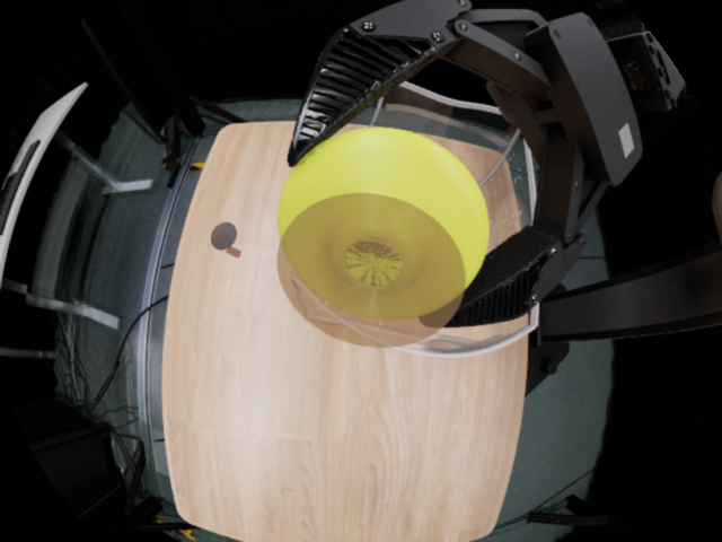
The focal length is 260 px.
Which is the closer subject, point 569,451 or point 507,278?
point 507,278

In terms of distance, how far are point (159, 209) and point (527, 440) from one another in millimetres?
2290

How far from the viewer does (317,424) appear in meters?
0.317

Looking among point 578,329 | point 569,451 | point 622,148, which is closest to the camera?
point 622,148

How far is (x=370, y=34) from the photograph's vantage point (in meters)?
0.061

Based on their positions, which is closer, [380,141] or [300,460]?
[380,141]

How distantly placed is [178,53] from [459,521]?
6.875 ft

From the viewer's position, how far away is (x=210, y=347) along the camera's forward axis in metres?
0.330

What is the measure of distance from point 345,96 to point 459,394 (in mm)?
394

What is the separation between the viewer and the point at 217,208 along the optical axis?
1.251 feet

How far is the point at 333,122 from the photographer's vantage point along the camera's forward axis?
0.077 metres

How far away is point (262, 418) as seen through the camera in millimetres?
312

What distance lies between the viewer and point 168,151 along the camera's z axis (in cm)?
116.4

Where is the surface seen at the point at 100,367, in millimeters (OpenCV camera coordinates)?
(-1441, 534, 837)

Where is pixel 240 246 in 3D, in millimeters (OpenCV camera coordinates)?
(-185, -37, 369)

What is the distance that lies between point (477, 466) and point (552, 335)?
50.7cm

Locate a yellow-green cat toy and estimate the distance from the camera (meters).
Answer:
(395,237), 0.068 meters

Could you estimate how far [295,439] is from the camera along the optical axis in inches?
12.14
